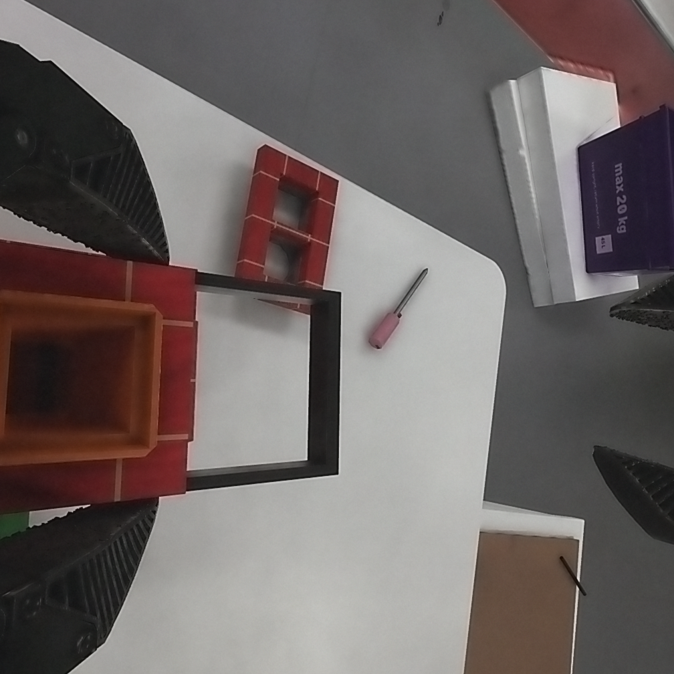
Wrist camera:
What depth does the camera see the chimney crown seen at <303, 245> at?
19.6 in
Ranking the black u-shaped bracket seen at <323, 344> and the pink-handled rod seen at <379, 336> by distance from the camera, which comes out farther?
The pink-handled rod
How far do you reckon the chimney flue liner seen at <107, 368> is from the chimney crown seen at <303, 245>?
13.4 in
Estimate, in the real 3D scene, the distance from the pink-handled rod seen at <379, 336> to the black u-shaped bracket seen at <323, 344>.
12.9 in
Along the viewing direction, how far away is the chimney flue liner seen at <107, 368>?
6.8 in
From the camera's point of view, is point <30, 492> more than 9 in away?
Nope
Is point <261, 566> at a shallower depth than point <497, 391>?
Yep
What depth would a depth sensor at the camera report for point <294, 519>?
19.5 in
